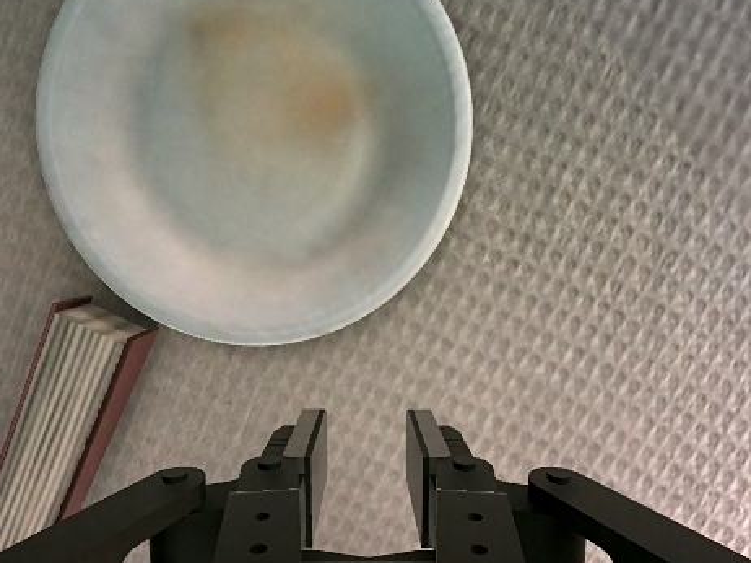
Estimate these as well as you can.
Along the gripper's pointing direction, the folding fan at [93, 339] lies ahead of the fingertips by 6 cm.
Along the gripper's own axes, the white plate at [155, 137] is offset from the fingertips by 9 cm to the left, 10 cm up and 9 cm forward.
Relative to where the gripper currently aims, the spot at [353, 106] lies 1 cm to the left and 11 cm up.
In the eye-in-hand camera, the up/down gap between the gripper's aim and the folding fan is 2 cm up.
